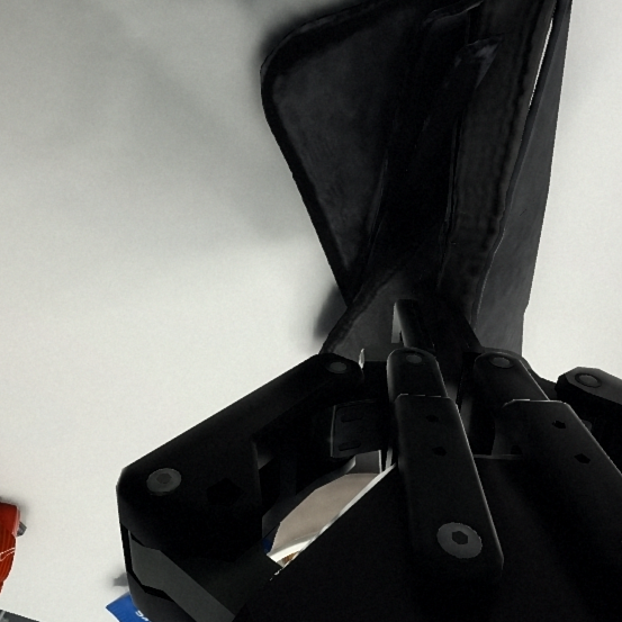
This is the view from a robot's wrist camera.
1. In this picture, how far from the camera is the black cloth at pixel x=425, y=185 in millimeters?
Roughly 188 millimeters from the viewpoint.
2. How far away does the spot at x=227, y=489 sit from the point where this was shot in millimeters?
85 millimeters.
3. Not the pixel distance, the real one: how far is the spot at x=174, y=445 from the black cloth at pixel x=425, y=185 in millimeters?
Looks like 135 millimeters.
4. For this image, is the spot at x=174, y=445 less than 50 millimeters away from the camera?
No.
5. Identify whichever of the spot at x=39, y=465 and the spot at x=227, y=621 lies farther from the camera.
Probably the spot at x=39, y=465.
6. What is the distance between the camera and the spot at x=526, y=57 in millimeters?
146 millimeters from the camera.
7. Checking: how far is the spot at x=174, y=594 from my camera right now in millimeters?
The camera is 83 millimeters from the spot at x=174, y=594.
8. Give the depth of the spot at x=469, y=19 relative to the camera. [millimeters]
Estimated at 160 millimeters.
